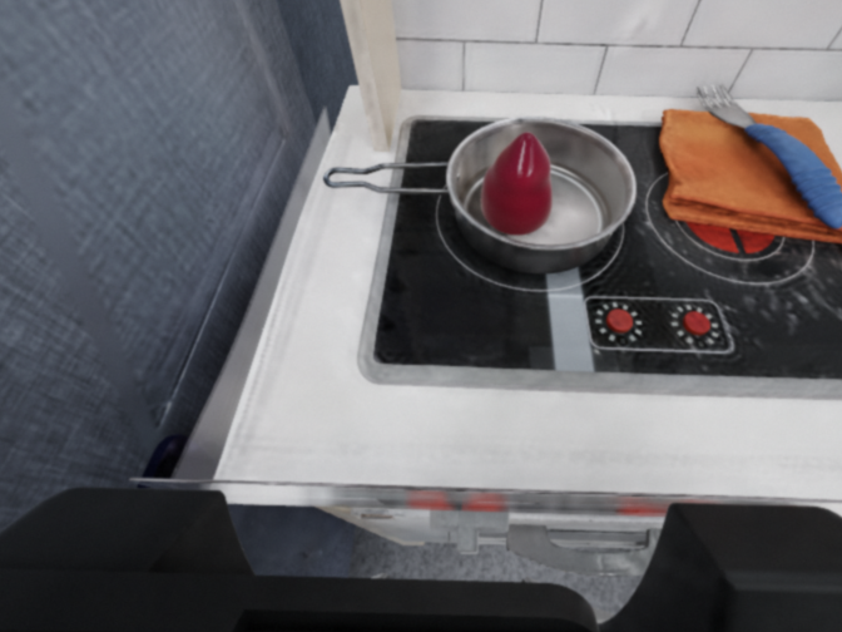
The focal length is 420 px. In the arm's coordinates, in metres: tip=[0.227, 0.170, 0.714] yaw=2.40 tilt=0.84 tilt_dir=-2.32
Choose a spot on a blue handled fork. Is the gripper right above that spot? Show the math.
Blue handled fork: pixel (827, 202)
Spot straight below the gripper: (459, 572)
Error right in the picture ~ 0.191 m
Error up in the picture ~ 0.171 m
Picture right, in the arm's axes = (cos(yaw), sin(yaw)) = (cos(2.40), sin(2.40)) = (-0.737, 0.675)
Picture up, in the arm's axes = (-sin(yaw), cos(yaw)) = (-0.675, -0.737)
Move = error right * picture right + error up * picture up = 0.191 * (-0.737, 0.675) + 0.171 * (-0.675, -0.737) = (-0.256, 0.003) m
New position = tip + move = (0.227, 0.170) + (-0.256, 0.003) = (-0.029, 0.173) m
Distance to move = sqrt((-0.256)**2 + 0.003**2) = 0.256 m
Lined up (within 0.02 m)? 0.256 >= 0.02, so no
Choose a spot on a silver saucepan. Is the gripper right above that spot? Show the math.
Silver saucepan: pixel (594, 203)
Spot straight below the gripper: (459, 572)
Error right in the picture ~ 0.074 m
Error up in the picture ~ 0.184 m
Picture right, in the arm's axes = (cos(yaw), sin(yaw)) = (cos(2.40), sin(2.40)) = (-0.737, 0.675)
Picture up, in the arm's axes = (-sin(yaw), cos(yaw)) = (-0.675, -0.737)
Move = error right * picture right + error up * picture up = 0.074 * (-0.737, 0.675) + 0.184 * (-0.675, -0.737) = (-0.179, -0.086) m
New position = tip + move = (0.227, 0.170) + (-0.179, -0.086) = (0.048, 0.084) m
Distance to move = sqrt((-0.179)**2 + (-0.086)**2) = 0.199 m
Lined up (within 0.02 m)? 0.199 >= 0.02, so no
